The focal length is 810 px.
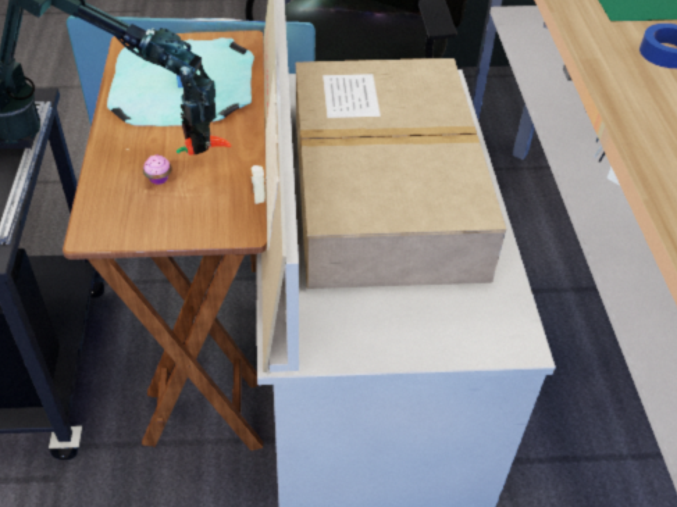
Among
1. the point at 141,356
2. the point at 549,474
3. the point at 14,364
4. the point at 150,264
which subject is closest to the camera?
the point at 14,364

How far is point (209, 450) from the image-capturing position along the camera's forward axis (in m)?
1.835

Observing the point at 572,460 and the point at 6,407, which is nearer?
the point at 6,407

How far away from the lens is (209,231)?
4.404 feet

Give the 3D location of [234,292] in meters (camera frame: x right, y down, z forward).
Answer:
(-0.281, 0.105, 2.161)

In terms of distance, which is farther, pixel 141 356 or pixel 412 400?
pixel 141 356

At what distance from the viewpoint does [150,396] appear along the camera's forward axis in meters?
1.927

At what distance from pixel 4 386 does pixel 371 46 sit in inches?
50.26

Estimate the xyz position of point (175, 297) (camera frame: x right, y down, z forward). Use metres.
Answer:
(-0.436, 0.119, 2.141)

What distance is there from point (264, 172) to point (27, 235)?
113.4 cm

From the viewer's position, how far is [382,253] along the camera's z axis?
1353 mm

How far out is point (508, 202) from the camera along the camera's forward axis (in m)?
2.440

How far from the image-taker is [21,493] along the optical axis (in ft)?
5.722

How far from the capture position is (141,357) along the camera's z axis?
200.4 centimetres

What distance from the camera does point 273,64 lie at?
1458 mm

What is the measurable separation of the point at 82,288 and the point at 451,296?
3.255 ft

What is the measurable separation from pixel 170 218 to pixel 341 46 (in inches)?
40.18
